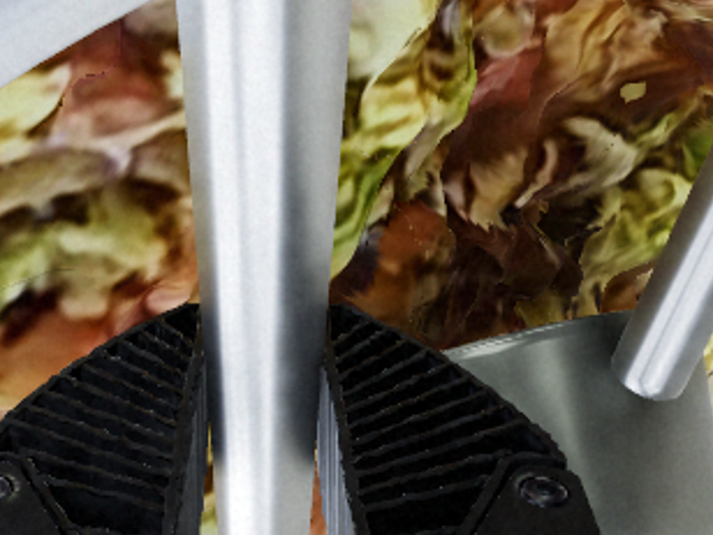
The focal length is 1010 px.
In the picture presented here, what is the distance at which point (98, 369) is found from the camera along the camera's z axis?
135mm

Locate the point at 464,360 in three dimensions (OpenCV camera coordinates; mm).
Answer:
(29, 25, 286)

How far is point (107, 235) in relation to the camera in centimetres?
25.5

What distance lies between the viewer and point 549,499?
0.116 m

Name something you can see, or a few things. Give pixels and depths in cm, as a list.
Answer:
- stew portion [554, 114]: 34.6 cm
- long steel ladle [642, 482]: 28.6 cm

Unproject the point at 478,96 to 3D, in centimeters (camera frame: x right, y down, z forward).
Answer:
(3.8, -5.4, 31.7)

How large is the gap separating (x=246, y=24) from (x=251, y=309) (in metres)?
0.041

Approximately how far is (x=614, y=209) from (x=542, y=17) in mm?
97

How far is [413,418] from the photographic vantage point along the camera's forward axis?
0.419ft

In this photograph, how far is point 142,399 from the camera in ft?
0.428

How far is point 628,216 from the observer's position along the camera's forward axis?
0.382 metres

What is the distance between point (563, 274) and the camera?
1.285 ft

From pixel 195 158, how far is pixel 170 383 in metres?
0.041

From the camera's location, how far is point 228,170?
4.11 inches
